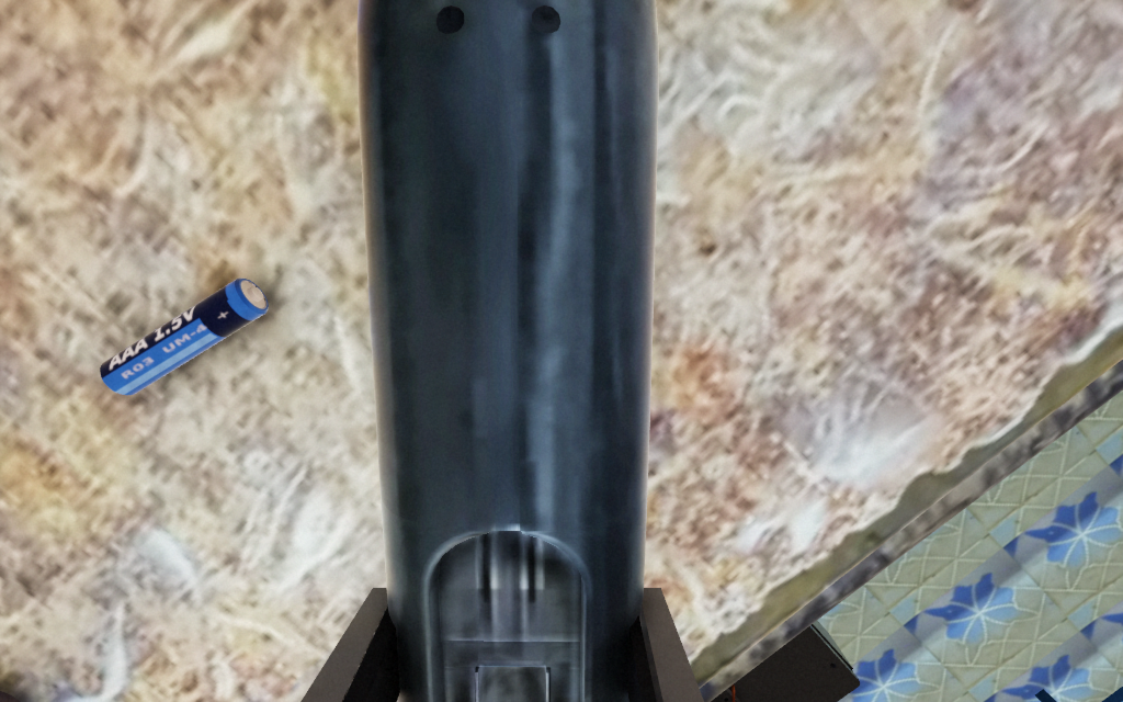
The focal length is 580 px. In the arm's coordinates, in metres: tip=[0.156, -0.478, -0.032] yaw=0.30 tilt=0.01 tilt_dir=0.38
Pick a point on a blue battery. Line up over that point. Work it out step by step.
Blue battery: pixel (173, 347)
Where the gripper would land: (530, 494)
Gap right in the picture ≈ -0.085 m
Gap up in the picture ≈ 0.043 m
Picture right, in the arm's axes = (cos(yaw), sin(yaw)) = (cos(0.30), sin(0.30)) = (0.955, 0.296)
Picture up, in the arm's axes = (-sin(yaw), cos(yaw)) = (-0.296, 0.955)
Move = gap right · picture right + gap up · picture up = -0.085 · (0.955, 0.296) + 0.043 · (-0.296, 0.955) = (-0.094, 0.016) m
Target = tip + move = (0.156, -0.478) + (-0.094, 0.016) = (0.062, -0.462) m
Length of the move = √((-0.094)² + 0.016²) = 0.095 m
Lined up before moving (within 0.02 m)? 0.095 ≥ 0.02, so no
